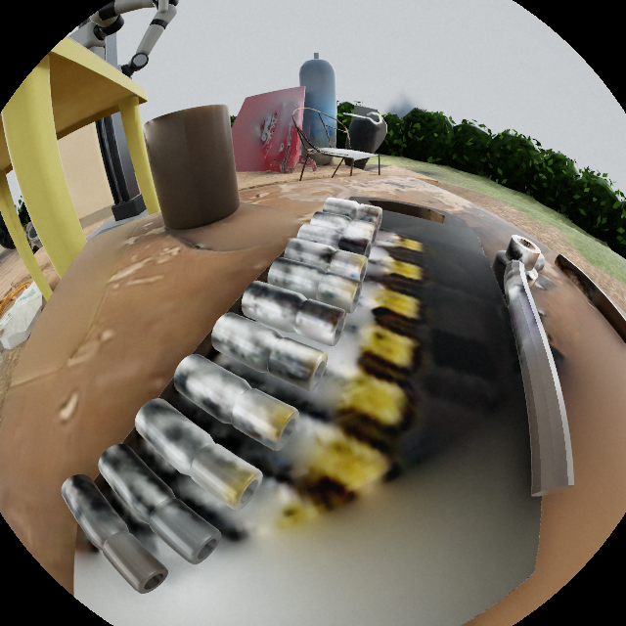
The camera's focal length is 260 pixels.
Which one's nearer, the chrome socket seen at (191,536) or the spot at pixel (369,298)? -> chrome socket seen at (191,536)
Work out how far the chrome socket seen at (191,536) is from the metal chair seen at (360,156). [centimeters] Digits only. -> 155.5
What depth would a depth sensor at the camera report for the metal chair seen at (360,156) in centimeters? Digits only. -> 124.3
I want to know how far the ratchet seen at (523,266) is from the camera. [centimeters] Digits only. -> 10.2
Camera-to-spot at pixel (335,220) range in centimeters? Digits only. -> 12.4
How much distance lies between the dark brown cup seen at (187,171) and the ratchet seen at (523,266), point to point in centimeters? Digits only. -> 22.7
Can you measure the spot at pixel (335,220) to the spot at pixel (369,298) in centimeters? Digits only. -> 4.9
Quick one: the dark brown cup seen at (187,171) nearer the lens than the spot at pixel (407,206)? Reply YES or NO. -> YES
